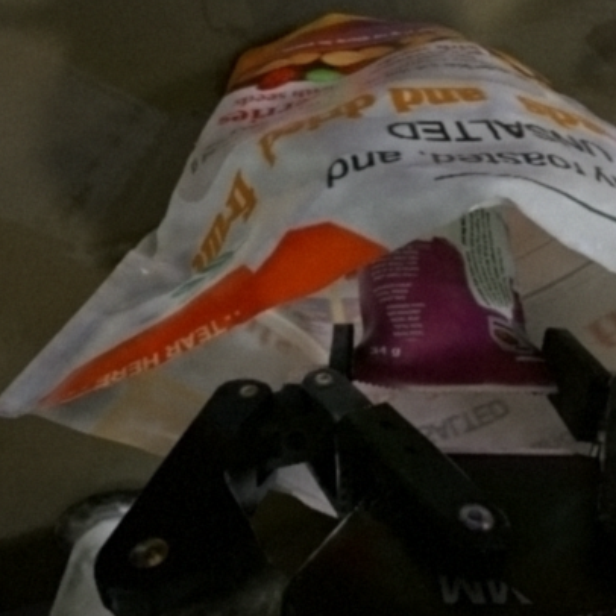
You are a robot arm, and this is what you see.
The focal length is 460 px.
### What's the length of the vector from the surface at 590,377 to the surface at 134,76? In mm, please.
309

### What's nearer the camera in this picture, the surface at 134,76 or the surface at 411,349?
surface at 411,349

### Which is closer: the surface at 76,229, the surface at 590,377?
surface at 590,377

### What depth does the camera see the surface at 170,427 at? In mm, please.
146

